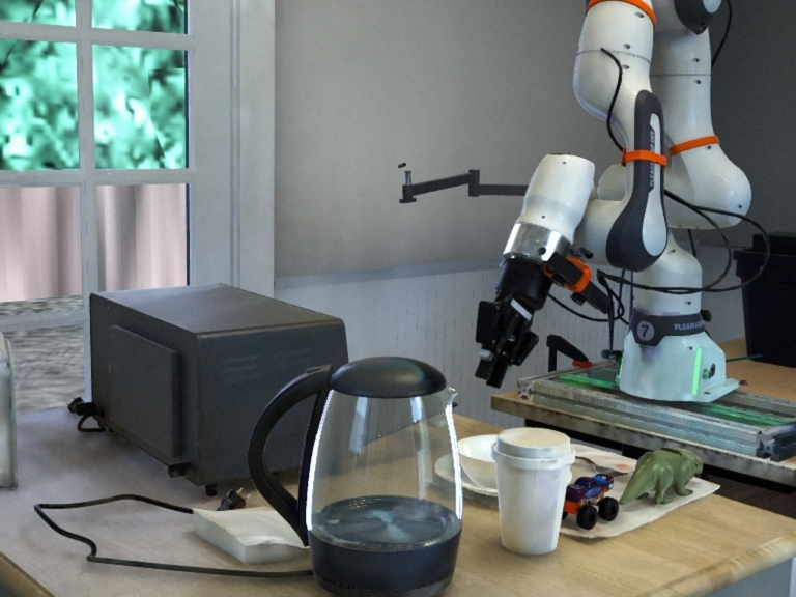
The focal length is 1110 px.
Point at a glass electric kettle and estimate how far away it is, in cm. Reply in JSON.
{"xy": [366, 536], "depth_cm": 103.0}
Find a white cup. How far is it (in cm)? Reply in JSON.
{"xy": [522, 513], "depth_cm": 116.3}
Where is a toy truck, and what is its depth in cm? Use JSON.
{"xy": [584, 491], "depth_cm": 124.8}
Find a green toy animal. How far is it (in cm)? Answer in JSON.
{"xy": [680, 466], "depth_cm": 135.3}
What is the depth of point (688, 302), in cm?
182.6
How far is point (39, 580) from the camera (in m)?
1.087
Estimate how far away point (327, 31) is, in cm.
316.3
